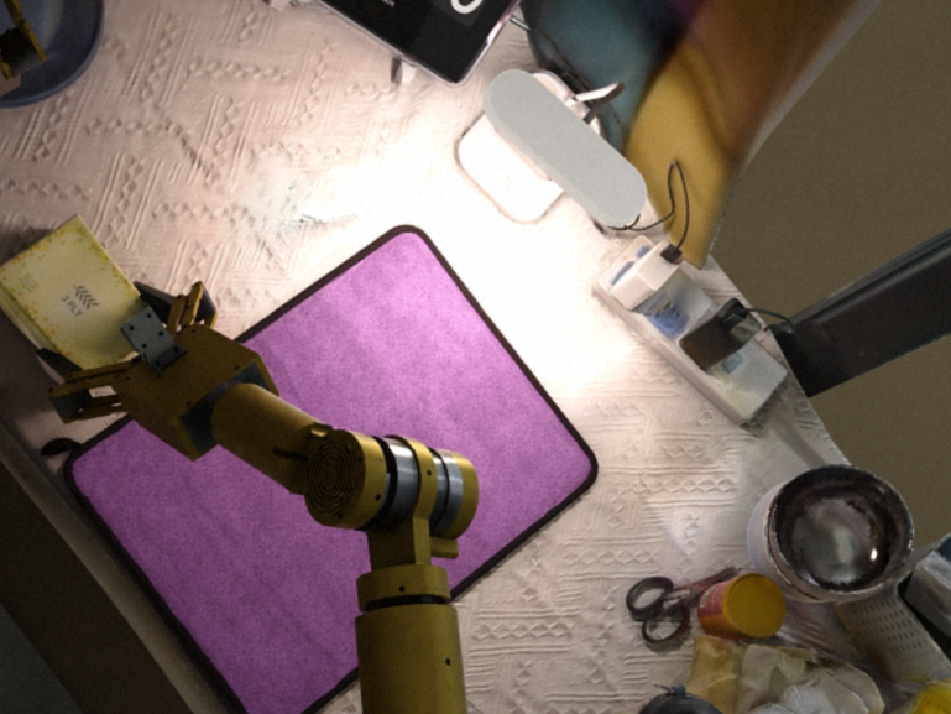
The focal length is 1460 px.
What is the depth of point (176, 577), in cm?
120.7
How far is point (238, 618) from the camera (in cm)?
121.5
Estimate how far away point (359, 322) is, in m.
1.295
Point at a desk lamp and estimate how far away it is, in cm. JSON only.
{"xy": [536, 126], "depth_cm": 109.2}
